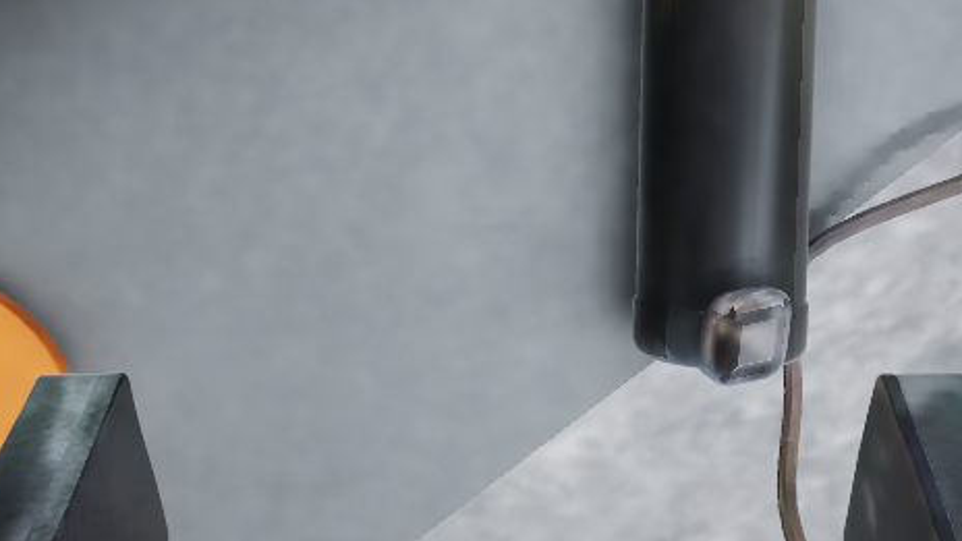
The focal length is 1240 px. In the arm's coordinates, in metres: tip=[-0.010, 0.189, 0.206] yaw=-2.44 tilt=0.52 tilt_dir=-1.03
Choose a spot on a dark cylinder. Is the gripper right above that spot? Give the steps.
Dark cylinder: pixel (720, 272)
Where the gripper would land: (444, 227)
Offset right in the picture ≈ 0.059 m
Offset up in the picture ≈ -0.006 m
Picture right, in the arm's axes = (cos(yaw), sin(yaw)) = (cos(-2.44), sin(-2.44)) = (-0.764, -0.645)
Picture up, in the arm's axes = (-sin(yaw), cos(yaw)) = (0.645, -0.764)
Move = offset right · picture right + offset up · picture up = 0.059 · (-0.764, -0.645) + (-0.006) · (0.645, -0.764) = (-0.049, -0.033) m
Target = tip + move = (-0.010, 0.189) + (-0.049, -0.033) = (-0.059, 0.156) m
Distance to move = √((-0.049)² + (-0.033)²) = 0.059 m
Lined up (within 0.02 m)? 0.059 ≥ 0.02, so no
